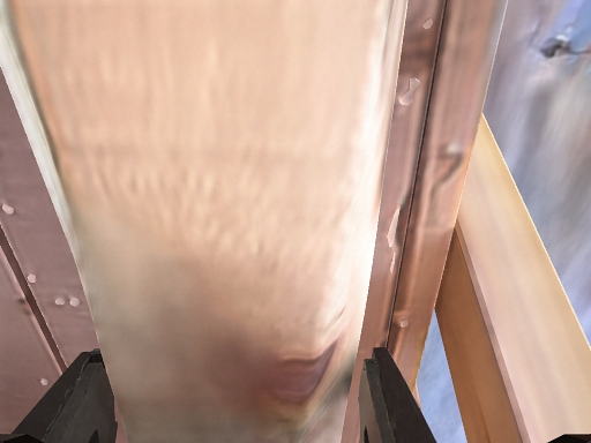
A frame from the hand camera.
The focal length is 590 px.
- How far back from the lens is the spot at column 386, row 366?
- Roughly 10.8 cm.
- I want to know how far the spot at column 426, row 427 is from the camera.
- Roughly 9.2 cm.
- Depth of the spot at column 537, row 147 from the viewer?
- Roughly 82.8 cm.
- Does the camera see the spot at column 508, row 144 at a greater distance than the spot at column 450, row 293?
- Yes.
